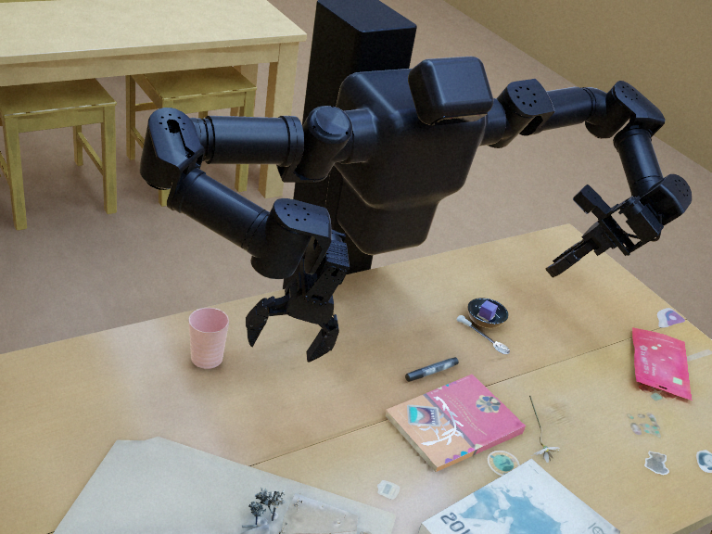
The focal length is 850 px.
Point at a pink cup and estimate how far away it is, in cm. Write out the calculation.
Pixel: (202, 349)
Opposite edges: (208, 307), (208, 368)
Apparent size = 368 - 307 = 61 px
True size: about 12.2 cm
Distance from the camera = focal length * true size / apparent size = 850 * 12.2 / 61 = 170.0 cm
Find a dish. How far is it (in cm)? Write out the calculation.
Pixel: (475, 308)
Opposite edges: (467, 306), (506, 319)
Apparent size = sqrt((506 - 467)^2 + (319 - 306)^2) = 41 px
True size: about 9.4 cm
Distance from the camera = focal length * true size / apparent size = 850 * 9.4 / 41 = 194.9 cm
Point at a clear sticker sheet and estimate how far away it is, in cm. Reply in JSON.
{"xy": [641, 426], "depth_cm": 175.9}
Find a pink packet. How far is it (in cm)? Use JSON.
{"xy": [660, 362], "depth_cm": 191.6}
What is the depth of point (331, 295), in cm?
142.5
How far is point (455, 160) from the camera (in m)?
1.729
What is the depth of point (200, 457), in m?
1.525
